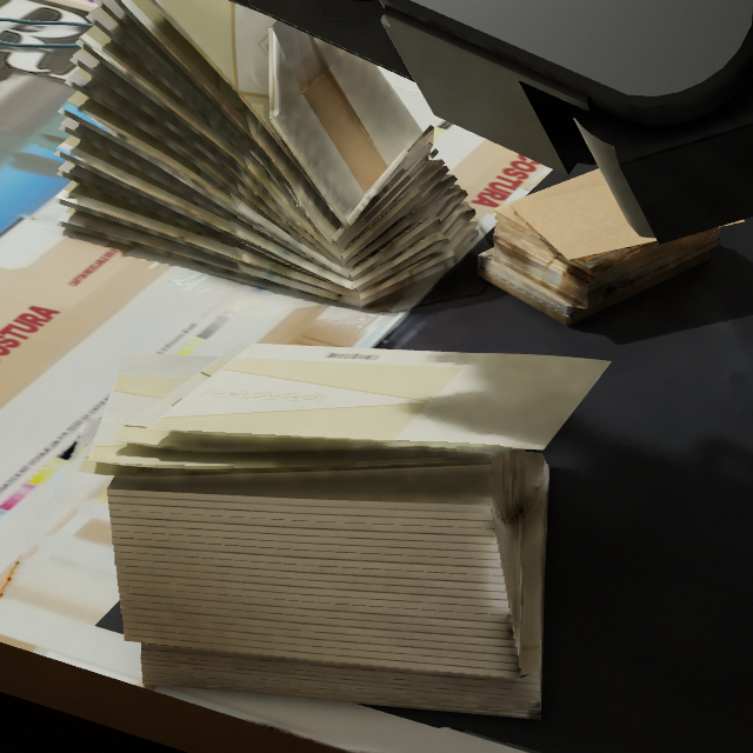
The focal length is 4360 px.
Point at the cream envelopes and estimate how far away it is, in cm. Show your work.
Position in the image: (279, 373)
Opposite edges: (196, 387), (578, 404)
Size in pixels = sqrt((578 - 196)^2 + (404 - 387)^2) = 382 px
Real size: about 17.6 cm
Depth = focal length * real size / size in pixels = 4360 * 17.6 / 382 = 200.9 cm
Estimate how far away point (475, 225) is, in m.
2.274
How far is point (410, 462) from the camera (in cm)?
189.1
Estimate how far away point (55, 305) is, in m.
2.225
